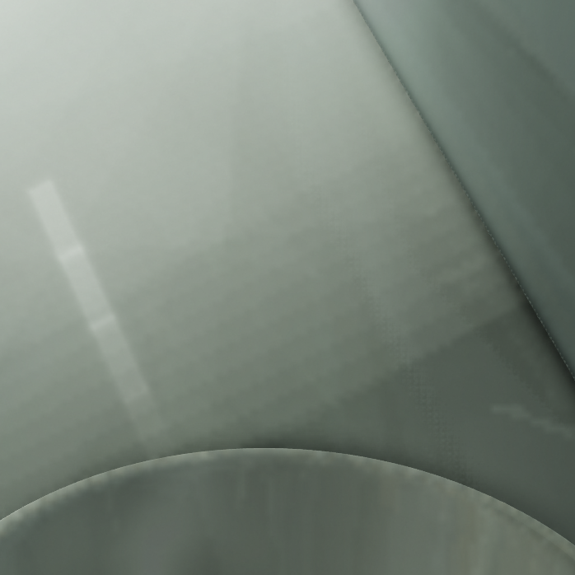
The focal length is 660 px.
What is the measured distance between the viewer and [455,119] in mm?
145

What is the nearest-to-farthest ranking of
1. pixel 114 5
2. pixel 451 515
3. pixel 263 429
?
pixel 451 515, pixel 263 429, pixel 114 5

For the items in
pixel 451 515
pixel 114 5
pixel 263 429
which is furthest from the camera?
pixel 114 5

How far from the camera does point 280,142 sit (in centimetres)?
16.7

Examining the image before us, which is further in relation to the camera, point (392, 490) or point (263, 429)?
point (263, 429)

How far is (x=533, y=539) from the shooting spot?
101 millimetres

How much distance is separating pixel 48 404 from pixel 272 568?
70 mm

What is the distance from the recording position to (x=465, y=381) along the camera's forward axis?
155 mm

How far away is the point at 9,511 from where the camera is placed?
0.158 metres

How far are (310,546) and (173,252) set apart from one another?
0.250 feet

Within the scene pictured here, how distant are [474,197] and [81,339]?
0.101 m

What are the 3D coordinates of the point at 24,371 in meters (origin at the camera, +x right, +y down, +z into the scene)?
(-0.066, 0.021, 0.163)

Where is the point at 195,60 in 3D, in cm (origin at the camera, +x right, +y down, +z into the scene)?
(-2.4, -6.0, 17.3)

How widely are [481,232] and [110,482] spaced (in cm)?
10.1

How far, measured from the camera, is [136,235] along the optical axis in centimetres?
16.6

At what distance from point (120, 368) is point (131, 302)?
0.016 metres

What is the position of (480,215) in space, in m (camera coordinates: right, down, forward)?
(0.046, -0.017, 0.160)

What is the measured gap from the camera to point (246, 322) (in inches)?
6.33

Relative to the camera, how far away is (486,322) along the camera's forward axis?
157 millimetres

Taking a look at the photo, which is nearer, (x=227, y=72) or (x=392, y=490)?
(x=392, y=490)

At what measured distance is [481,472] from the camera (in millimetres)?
152

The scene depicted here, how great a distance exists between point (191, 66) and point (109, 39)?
25mm

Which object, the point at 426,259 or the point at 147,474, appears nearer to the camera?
the point at 147,474
